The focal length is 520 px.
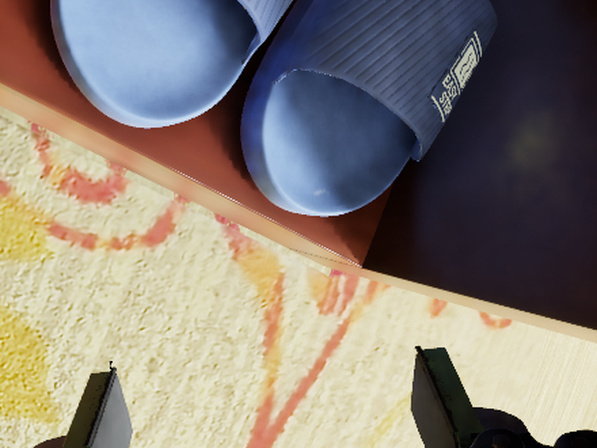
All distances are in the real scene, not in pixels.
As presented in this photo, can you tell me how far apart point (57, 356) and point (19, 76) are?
0.19 meters

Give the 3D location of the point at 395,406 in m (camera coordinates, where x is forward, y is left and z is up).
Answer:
(0.496, -0.099, -0.182)

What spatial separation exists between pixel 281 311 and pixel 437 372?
0.28 metres

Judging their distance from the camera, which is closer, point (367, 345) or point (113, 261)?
point (113, 261)

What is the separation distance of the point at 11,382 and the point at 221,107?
220mm

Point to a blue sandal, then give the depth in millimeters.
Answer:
[390,72], 242 millimeters

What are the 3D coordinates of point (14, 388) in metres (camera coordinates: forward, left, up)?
(0.292, 0.183, -0.108)

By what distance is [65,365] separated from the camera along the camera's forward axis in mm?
312

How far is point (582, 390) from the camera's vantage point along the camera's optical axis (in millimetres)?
783

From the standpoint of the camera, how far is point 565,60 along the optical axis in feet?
0.86

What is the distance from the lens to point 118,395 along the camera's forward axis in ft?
0.45

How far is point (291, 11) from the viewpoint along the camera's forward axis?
10.74 inches

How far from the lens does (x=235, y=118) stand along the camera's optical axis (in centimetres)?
26.7

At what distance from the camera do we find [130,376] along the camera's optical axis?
0.34 m

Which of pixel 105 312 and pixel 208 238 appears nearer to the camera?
pixel 105 312

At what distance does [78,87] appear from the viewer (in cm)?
21.9

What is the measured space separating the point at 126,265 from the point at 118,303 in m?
0.03
